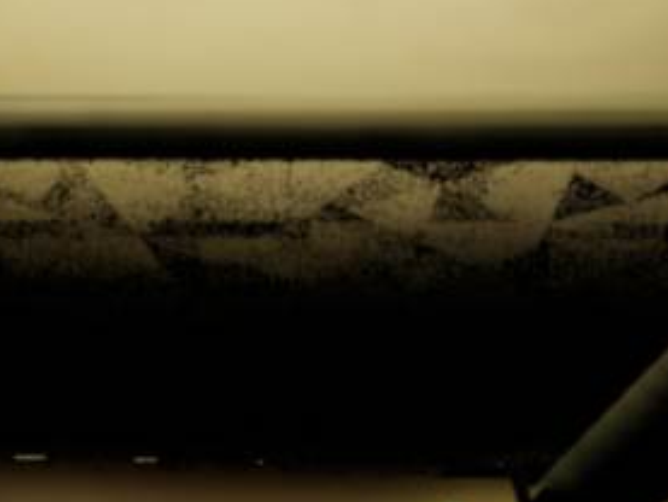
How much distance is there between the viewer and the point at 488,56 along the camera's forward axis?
0.193 metres

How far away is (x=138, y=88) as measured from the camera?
0.648 feet

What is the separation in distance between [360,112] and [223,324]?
144 mm

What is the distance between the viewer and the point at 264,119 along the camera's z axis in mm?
199

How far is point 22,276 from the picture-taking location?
283mm

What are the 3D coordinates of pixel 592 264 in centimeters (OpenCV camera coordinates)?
(8.2, 0.3, 28.3)

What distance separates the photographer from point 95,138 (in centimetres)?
19.9

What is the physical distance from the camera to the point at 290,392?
1.273 feet

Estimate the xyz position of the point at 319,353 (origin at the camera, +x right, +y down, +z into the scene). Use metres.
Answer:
(-0.007, 0.041, 0.348)

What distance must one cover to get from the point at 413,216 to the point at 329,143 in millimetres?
58

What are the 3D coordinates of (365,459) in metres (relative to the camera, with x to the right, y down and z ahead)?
(0.015, 0.115, 0.486)

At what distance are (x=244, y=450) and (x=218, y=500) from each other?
124 millimetres

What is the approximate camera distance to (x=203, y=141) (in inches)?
7.92

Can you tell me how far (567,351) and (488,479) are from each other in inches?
7.78

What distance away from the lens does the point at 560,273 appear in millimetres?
289

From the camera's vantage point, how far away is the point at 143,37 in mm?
182
